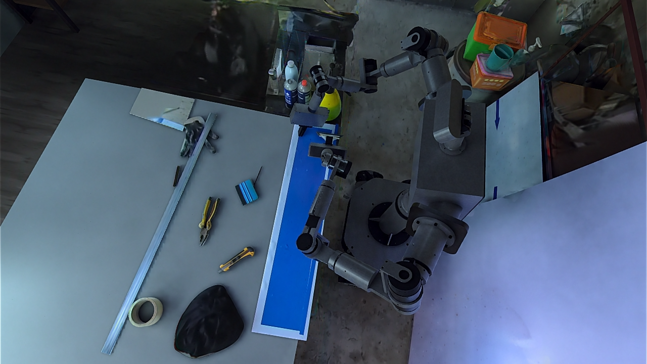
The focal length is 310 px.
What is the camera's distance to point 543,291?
3.887 feet

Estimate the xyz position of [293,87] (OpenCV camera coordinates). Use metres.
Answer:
(-0.146, -0.458, 1.513)

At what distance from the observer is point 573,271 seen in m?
1.086

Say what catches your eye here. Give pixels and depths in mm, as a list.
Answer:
- blue card squeegee (247,191): 1300 mm
- black bag (220,323): 1103 mm
- work glove (197,122): 1391 mm
- spray can (292,85): 1507 mm
- teal cup (504,53): 1776 mm
- metal ruler (131,296): 1144 mm

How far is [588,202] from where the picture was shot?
43.22 inches

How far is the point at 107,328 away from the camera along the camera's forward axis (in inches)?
43.64

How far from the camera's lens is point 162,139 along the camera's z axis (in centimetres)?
137.4

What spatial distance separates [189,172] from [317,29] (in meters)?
1.086

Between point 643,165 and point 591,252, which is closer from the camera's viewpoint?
point 643,165

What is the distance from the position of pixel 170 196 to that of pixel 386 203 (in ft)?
3.624

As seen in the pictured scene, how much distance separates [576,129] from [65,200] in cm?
226.0

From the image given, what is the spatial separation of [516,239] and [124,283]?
162.1 cm

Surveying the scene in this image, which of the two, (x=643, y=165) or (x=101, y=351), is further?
(x=101, y=351)

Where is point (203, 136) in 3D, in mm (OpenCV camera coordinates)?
(-529, -199, 1373)

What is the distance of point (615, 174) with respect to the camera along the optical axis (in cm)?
102.9

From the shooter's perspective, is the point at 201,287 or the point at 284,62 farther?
the point at 284,62

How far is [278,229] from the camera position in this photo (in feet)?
4.121

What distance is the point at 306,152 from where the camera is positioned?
1381mm
